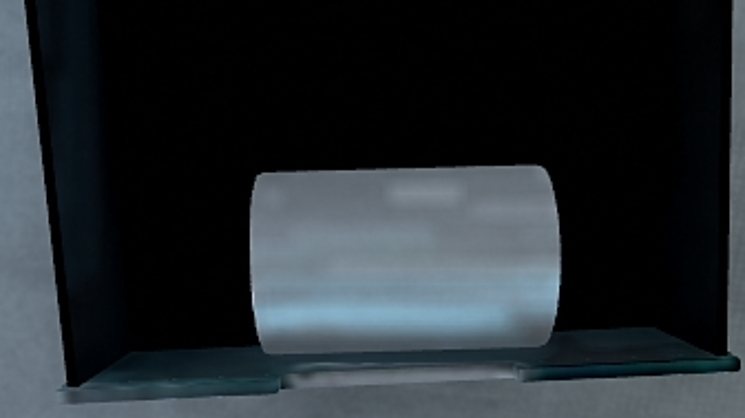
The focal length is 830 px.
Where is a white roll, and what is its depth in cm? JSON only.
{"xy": [405, 268], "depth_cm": 15.9}
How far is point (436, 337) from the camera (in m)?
0.168
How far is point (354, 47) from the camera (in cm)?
18.8
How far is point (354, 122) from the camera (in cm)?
19.1
